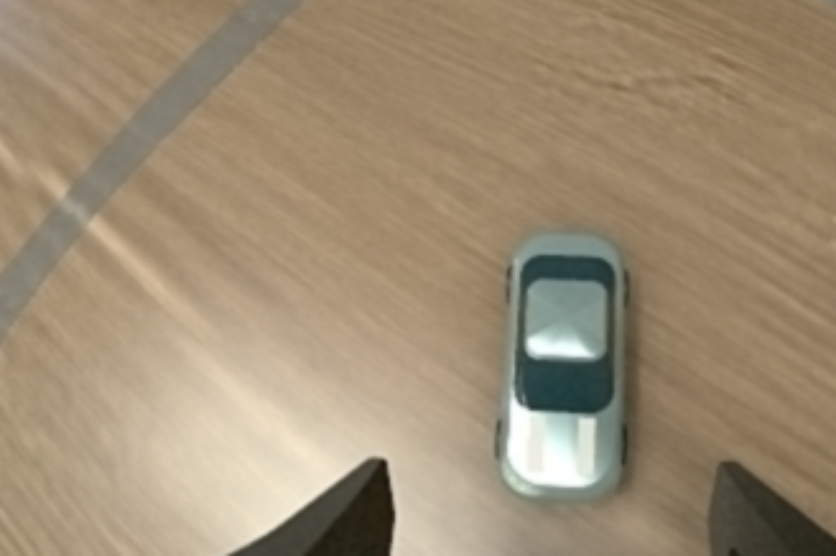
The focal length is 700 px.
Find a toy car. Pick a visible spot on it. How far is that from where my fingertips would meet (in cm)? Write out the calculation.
Where the fingertips would meet: pixel (552, 490), depth ≈ 11.4 cm
Toy car: pixel (533, 437), depth ≈ 16.5 cm
Ahead = object depth − fingertip depth = 16.5 − 11.4 = 5.1 cm
Right of the fingertips ≈ -0.1 cm
Down from the fingertips ≈ 0.2 cm
Distance = √(ahead² + right² + down²) = √(5.1² + (-0.1)² + 0.2²) = 5.1 cm
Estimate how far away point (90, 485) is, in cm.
17.9
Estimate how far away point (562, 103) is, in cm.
21.6
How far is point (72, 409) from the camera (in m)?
0.188
